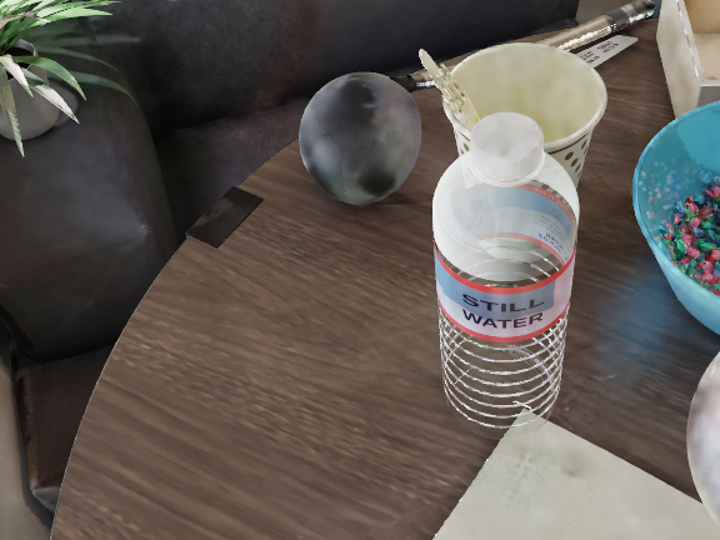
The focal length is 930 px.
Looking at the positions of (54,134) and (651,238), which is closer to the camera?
(651,238)

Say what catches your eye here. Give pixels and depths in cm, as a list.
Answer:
- water bottle [528,270]: 38.0 cm
- ladle [344,128]: 57.7 cm
- blue bowl [675,175]: 55.4 cm

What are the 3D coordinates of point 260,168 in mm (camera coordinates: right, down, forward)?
(-70, -71, 653)

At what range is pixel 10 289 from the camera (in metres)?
1.263

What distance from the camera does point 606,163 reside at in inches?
24.46

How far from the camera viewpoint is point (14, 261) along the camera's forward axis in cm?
126.0

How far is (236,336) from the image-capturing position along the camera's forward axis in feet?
1.840

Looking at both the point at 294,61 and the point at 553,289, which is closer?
the point at 553,289

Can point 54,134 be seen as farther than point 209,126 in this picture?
No

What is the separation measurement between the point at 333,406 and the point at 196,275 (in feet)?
0.447

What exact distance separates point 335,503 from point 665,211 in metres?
0.260

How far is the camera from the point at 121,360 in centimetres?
55.9

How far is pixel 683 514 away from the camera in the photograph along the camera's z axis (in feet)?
1.492

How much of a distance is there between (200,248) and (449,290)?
0.809 feet

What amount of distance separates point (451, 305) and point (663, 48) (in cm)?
36.2

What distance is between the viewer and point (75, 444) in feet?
1.723

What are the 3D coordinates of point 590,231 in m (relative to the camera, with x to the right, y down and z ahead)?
(0.147, -0.024, 0.584)

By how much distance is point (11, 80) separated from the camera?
4.267 feet
